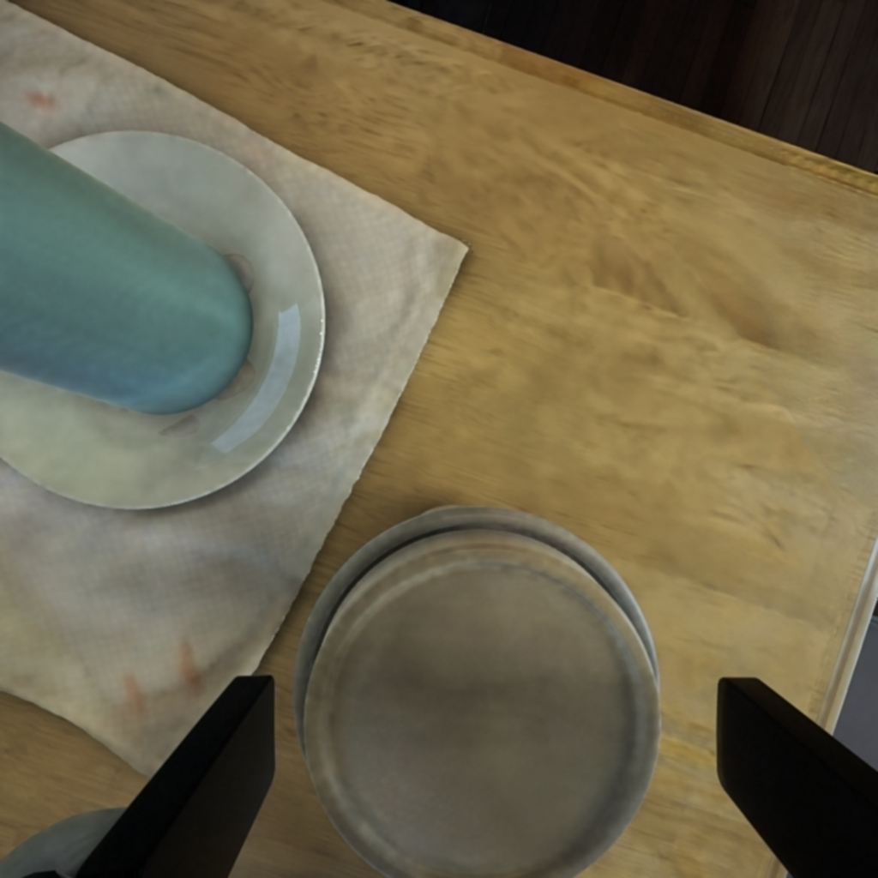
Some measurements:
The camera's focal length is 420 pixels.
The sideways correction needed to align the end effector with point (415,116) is 2.3 centimetres left.
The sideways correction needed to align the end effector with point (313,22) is 7.4 centimetres left.
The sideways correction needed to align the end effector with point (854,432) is 20.3 centimetres right.
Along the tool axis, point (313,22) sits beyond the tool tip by 12.4 centimetres.
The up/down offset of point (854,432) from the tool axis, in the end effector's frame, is 5.5 centimetres up.
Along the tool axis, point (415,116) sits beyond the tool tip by 12.4 centimetres.
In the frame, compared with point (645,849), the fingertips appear higher.
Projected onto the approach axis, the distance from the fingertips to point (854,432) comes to 12.2 centimetres.
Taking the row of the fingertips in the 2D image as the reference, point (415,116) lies above it.
